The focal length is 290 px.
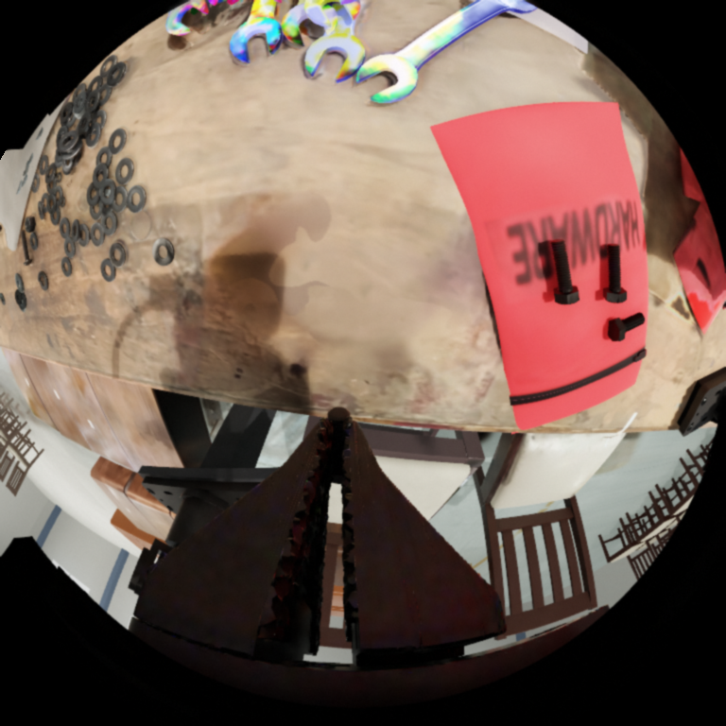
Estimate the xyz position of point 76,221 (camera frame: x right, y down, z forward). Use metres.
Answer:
(-0.192, -0.094, 0.105)

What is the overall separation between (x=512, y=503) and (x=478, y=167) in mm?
943

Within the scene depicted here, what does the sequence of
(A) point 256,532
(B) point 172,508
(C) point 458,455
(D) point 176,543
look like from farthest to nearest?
(C) point 458,455 → (B) point 172,508 → (D) point 176,543 → (A) point 256,532

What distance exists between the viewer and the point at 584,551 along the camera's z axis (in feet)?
2.029

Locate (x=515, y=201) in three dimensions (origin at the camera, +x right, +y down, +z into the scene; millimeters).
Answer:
(68, -72, 101)

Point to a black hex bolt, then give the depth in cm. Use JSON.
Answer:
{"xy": [615, 334], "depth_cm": 11.8}

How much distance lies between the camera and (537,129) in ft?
0.257

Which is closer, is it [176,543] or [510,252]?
[510,252]

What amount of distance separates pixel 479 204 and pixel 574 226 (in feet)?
0.166

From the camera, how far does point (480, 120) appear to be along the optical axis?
8.3 cm

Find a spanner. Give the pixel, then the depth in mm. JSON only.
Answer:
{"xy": [423, 45], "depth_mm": 64}

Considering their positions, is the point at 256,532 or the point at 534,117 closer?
the point at 256,532

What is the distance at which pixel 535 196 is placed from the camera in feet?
0.318

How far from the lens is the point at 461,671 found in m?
0.018

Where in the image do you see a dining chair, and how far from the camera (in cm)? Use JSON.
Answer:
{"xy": [555, 458], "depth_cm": 62.1}

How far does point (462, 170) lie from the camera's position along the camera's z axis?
99mm

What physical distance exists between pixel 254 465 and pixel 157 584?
0.316 metres

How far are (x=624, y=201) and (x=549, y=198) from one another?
54 millimetres

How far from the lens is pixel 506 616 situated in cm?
52.4

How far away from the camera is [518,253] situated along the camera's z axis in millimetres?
116
